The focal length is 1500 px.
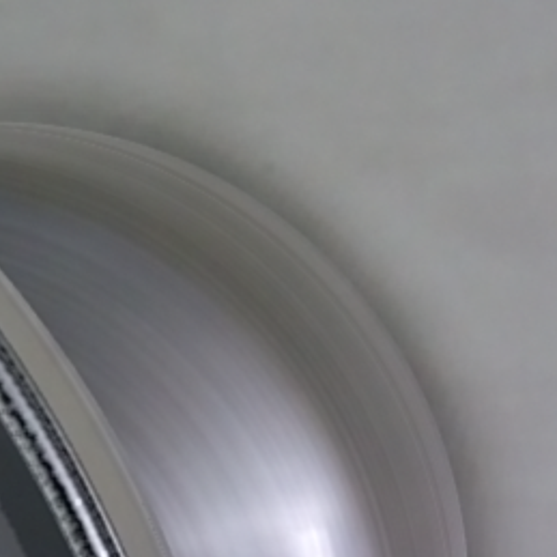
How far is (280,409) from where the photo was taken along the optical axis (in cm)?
17.4

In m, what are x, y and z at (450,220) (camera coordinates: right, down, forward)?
(0.024, -0.008, 0.220)

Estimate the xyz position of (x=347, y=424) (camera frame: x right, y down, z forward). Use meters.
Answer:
(0.008, 0.018, 0.181)

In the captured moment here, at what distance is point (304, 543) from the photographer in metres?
0.170

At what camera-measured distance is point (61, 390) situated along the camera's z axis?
8.1 centimetres

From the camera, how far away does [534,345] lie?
0.218 m

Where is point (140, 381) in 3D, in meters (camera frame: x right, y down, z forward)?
(-0.015, 0.012, 0.169)

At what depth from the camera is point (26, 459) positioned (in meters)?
0.076

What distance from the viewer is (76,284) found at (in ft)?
0.566

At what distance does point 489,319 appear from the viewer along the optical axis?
0.219 m

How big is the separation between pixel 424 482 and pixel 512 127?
0.054m

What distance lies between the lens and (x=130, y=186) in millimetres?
190

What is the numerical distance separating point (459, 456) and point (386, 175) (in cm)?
4.2

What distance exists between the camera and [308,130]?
222 mm
